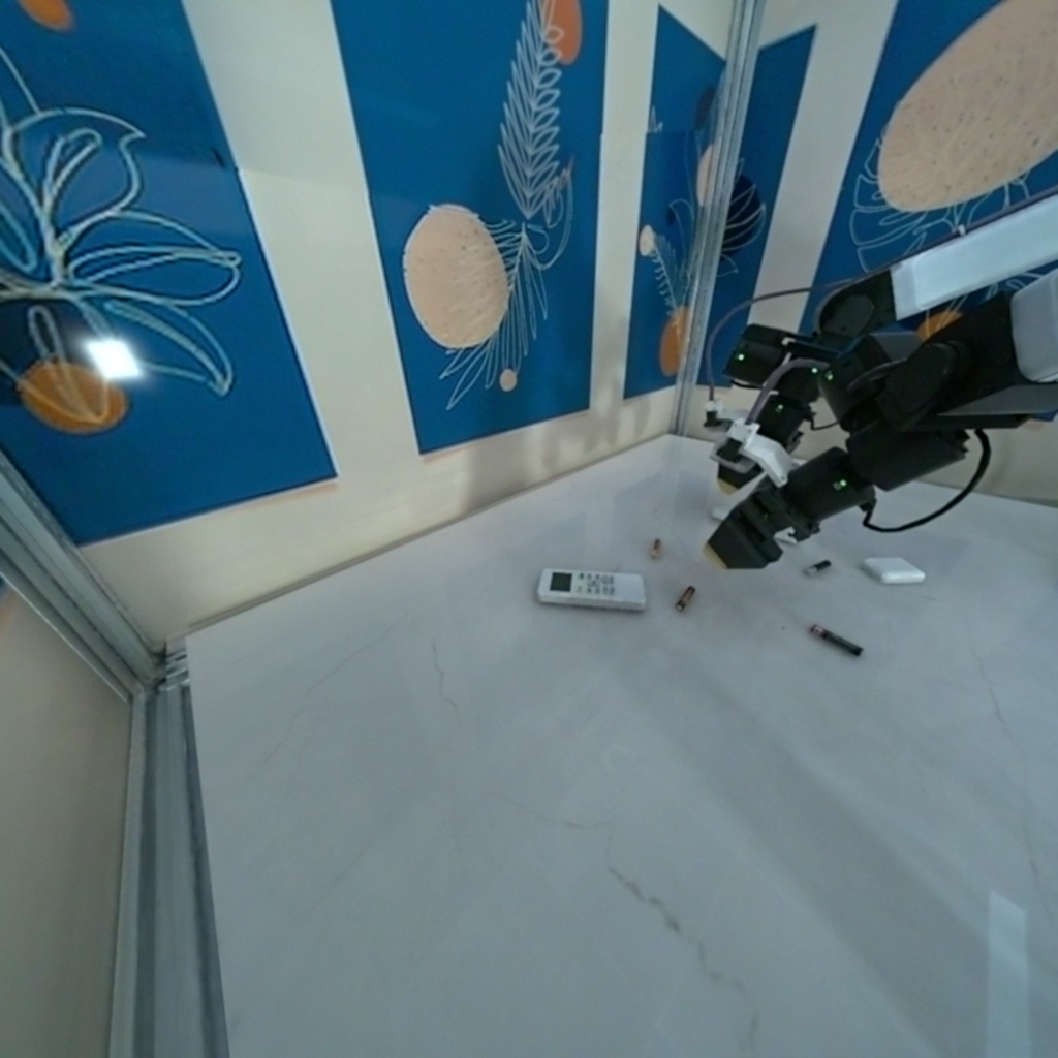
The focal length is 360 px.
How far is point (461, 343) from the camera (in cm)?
55.4
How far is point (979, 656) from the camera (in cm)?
36.0
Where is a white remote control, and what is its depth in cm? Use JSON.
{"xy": [553, 586], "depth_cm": 45.6}
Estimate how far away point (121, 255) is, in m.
0.317
